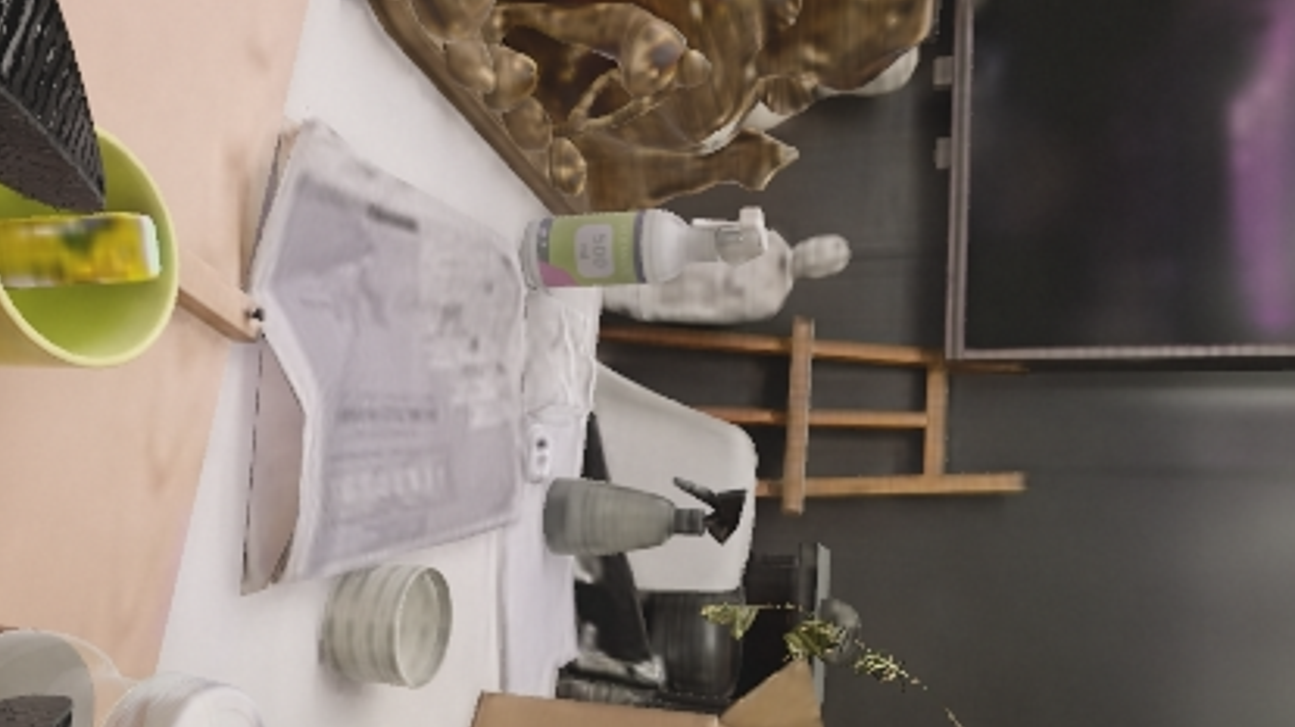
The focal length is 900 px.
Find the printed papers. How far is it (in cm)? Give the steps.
Pixel: (357, 404)
Edge pixels: (383, 561), (387, 172)
Span in the image = √((387 - 383)² + (561 - 172)²) = 389 px
Real span ≈ 26.8 cm
Depth = focal length × real span / span in the image = 900 × 26.8 / 389 = 62.0 cm
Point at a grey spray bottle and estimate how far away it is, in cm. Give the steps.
Pixel: (613, 513)
Edge pixels: (543, 516), (674, 516)
Span in the image = 674 - 543 = 131 px
Real span ≈ 13.6 cm
Depth = focal length × real span / span in the image = 900 × 13.6 / 131 = 93.4 cm
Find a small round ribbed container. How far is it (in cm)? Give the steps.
Pixel: (382, 622)
Edge pixels: (381, 682), (393, 561)
Span in the image = √((393 - 381)² + (682 - 561)²) = 122 px
Real span ≈ 8.0 cm
Depth = focal length × real span / span in the image = 900 × 8.0 / 122 = 59.0 cm
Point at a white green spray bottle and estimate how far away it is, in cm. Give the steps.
Pixel: (569, 263)
Edge pixels: (521, 255), (767, 238)
Span in the image = √((767 - 521)² + (255 - 238)²) = 247 px
Real span ≈ 23.1 cm
Depth = focal length × real span / span in the image = 900 × 23.1 / 247 = 84.2 cm
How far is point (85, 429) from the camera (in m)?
0.41
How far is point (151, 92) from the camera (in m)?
0.43
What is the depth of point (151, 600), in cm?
44.8
